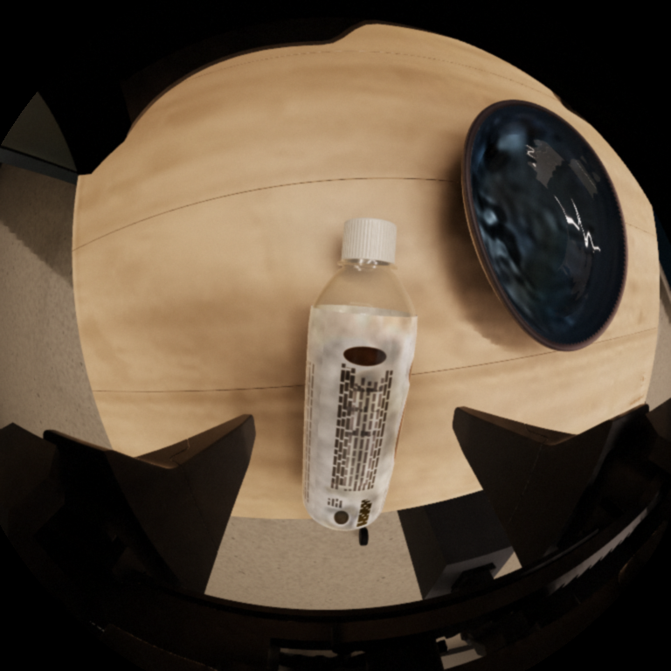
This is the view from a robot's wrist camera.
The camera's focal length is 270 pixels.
With the spot at pixel (504, 149) set to zero depth, the dark blue ceramic bowl @ (577, 283) sits at 2.3cm.
The spot at pixel (480, 462) sits 8.1cm from the camera.
Comparing how far the white bottle @ (345, 424) and the spot at pixel (383, 118) are from the camera, the farther is the spot at pixel (383, 118).
The actual distance between the dark blue ceramic bowl @ (577, 283) and the white bottle @ (345, 424) is close to 24.1cm.
The spot at pixel (144, 144) and the spot at pixel (210, 176) are 9.7cm apart.
The distance separating the spot at pixel (385, 441) and the spot at pixel (504, 149) is roughly 23.8cm.
The distance between the lens and the spot at pixel (612, 293) is 14.7cm.
